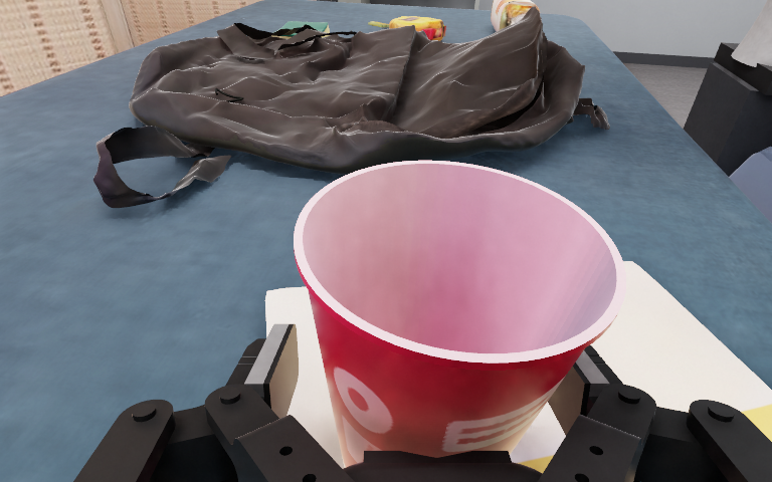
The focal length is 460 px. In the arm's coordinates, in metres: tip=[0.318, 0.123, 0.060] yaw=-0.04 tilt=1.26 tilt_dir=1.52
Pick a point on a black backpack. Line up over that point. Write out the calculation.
Black backpack: at (356, 109)
Going straight down, the gripper lands at: (412, 383)
Error right in the image ≈ -0.035 m
Error up in the image ≈ 0.280 m
Image right, in the arm's axes = (cos(yaw), sin(yaw)) = (cos(-0.04), sin(-0.04)) = (0.999, -0.040)
Image up, in the arm's axes = (-sin(yaw), cos(yaw)) = (0.040, 0.999)
Move = error right × image right + error up × image up = -0.035 × (0.999, -0.040) + 0.280 × (0.040, 0.999) = (-0.024, 0.281) m
New position = tip + move = (0.318, 0.123) + (-0.024, 0.281) = (0.294, 0.404) m
Length of the move = √((-0.024)² + 0.281²) = 0.282 m
Lined up before moving (within 0.02 m)? 0.282 ≥ 0.02, so no
